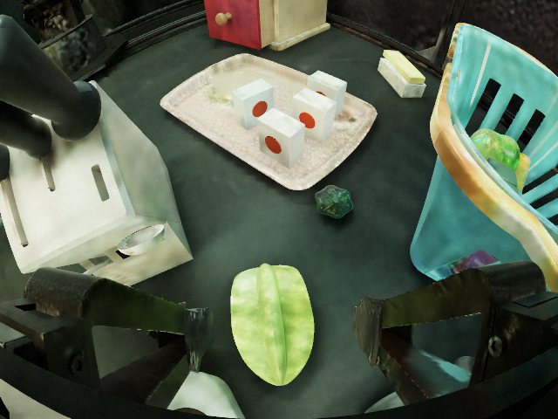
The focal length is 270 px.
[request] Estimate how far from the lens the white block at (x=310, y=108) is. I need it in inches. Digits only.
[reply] 8.7
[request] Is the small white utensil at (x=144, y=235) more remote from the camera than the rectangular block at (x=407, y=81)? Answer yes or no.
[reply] No
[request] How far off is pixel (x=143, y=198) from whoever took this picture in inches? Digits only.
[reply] 4.6
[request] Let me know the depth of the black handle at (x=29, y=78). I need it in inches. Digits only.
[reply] 1.7
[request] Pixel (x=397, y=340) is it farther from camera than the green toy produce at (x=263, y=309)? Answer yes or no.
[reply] No
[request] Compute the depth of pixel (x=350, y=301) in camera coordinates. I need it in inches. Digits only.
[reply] 6.9
